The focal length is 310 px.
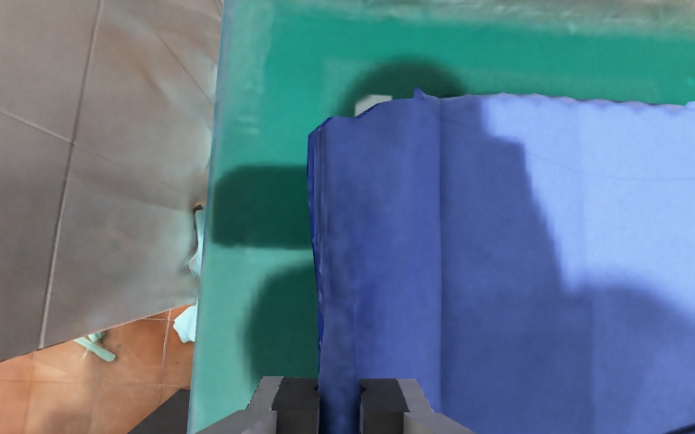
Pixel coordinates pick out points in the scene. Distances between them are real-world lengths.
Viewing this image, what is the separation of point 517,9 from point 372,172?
215mm

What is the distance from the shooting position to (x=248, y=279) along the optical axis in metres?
0.21

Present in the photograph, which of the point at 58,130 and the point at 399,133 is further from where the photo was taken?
the point at 58,130

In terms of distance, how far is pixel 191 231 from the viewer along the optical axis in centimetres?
91.2

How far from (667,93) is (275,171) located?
30.0 centimetres

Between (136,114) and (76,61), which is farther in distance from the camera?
(136,114)

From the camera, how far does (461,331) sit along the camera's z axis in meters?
0.18

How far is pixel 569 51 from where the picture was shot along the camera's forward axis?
232 millimetres

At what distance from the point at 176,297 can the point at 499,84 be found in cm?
91.3

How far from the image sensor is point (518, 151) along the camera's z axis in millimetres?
208

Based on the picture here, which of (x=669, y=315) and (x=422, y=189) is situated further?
(x=669, y=315)

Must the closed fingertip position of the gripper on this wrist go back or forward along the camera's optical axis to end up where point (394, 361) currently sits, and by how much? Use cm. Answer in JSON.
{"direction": "forward", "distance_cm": 5.0}

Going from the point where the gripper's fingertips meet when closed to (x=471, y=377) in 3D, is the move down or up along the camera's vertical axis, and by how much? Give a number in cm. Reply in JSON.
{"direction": "down", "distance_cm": 4.9}

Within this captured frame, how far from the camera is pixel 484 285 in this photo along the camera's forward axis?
0.19 metres

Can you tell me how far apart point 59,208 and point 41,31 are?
0.840 ft

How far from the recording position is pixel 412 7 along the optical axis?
23.0 centimetres

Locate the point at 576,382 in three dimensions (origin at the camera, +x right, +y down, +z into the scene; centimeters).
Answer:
(15.4, 11.1, 20.5)

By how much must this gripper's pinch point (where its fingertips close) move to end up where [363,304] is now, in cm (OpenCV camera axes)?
(0.7, -2.1, 1.7)

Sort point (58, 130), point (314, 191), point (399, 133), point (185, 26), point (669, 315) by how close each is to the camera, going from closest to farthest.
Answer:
point (314, 191), point (399, 133), point (669, 315), point (58, 130), point (185, 26)

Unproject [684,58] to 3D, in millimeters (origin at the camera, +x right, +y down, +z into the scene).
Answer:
(259, -122, 235)

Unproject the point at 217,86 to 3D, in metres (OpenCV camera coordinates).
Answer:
(-0.093, -0.094, 0.220)

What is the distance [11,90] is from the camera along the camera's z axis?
1.317ft

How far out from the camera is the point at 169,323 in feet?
3.30

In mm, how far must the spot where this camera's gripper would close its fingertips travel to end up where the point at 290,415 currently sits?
23

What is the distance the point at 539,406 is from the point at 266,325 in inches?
7.30

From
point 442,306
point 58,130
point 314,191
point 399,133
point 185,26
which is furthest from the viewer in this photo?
point 185,26

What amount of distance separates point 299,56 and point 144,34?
2.137 feet
